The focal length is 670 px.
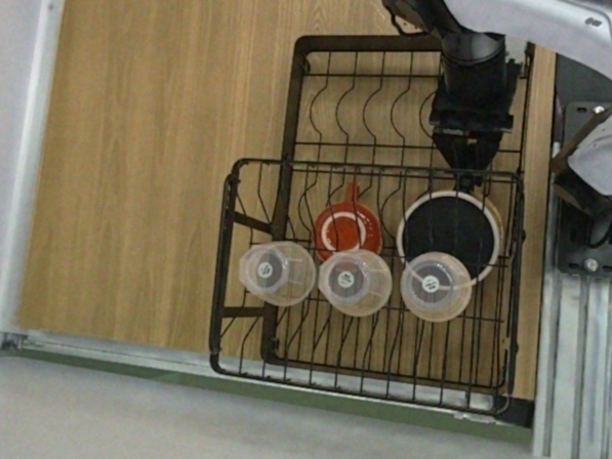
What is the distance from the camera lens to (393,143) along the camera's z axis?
86.5cm

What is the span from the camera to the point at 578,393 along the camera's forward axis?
0.794m

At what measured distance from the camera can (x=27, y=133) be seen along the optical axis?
3.297 ft

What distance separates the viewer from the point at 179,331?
90.4cm

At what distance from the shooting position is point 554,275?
81.4 cm

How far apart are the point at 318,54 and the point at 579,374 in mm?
511

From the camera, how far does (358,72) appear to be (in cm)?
88.6

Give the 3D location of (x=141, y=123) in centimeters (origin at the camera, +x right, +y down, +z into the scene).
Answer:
(-23.5, -15.2, 95.0)

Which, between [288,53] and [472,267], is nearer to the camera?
[472,267]

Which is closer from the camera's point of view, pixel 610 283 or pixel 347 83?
pixel 610 283

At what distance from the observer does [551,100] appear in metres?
0.827

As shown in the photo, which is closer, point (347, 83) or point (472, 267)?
point (472, 267)

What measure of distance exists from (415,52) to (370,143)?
13.1 cm

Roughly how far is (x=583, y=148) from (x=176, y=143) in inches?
21.11

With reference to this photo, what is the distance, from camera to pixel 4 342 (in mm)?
986

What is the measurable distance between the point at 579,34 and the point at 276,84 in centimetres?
53.7

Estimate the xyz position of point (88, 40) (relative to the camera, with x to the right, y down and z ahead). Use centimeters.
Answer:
(-32.5, -28.3, 98.6)
